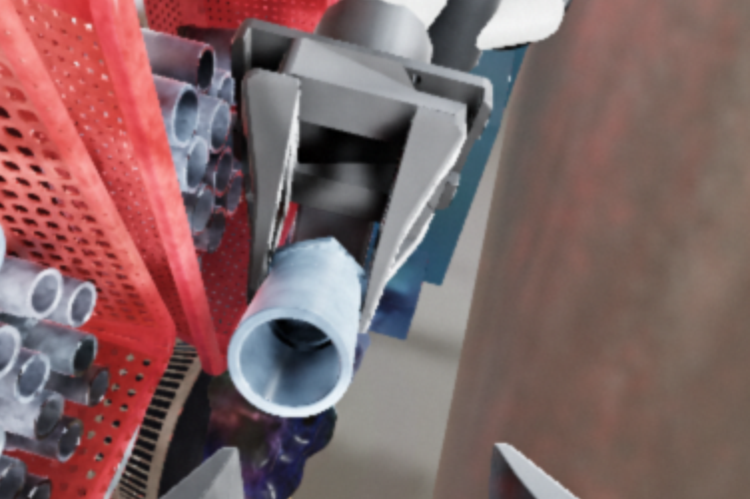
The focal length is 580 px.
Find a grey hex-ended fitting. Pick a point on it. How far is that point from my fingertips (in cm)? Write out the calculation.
Where the fingertips would meet: at (365, 471), depth: about 11.5 cm
Grey hex-ended fitting: at (282, 344), depth: about 18.9 cm
Forward = object depth - fingertip depth = 18.9 - 11.5 = 7.4 cm
Right of the fingertips: about -2.7 cm
Down from the fingertips: about -1.9 cm
Total distance = sqrt(forward^2 + right^2 + down^2) = sqrt(7.4^2 + (-2.7)^2 + (-1.9)^2) = 8.1 cm
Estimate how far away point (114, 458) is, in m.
0.387
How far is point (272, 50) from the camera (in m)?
0.225
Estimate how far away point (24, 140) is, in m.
0.254
